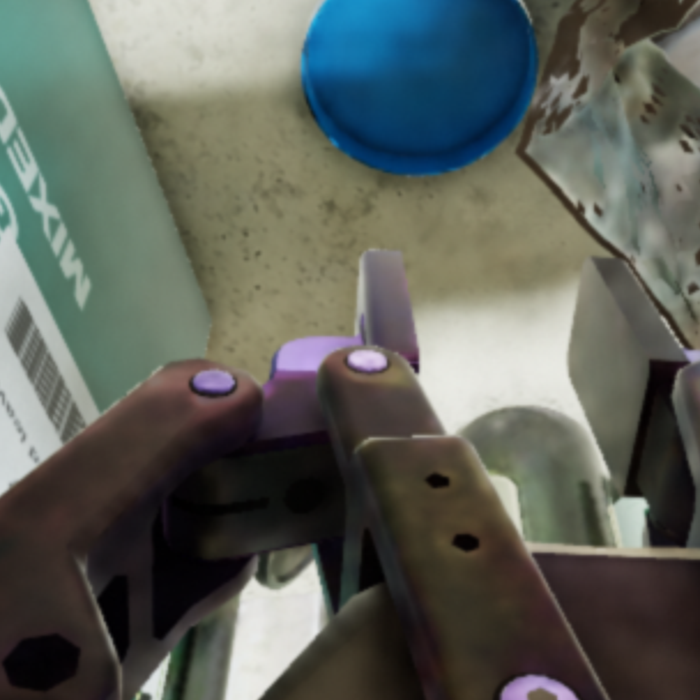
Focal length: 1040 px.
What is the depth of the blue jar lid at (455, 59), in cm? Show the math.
Real size ≈ 9.7 cm
Endpoints: (302, 59), (538, 59)
Apparent size = 538 − 302 = 236 px
Depth = focal length × real size ÷ apparent size = 1040 × 9.7 ÷ 236 = 42.7 cm
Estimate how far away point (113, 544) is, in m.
0.098
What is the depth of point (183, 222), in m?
0.487
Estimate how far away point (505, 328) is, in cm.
51.0
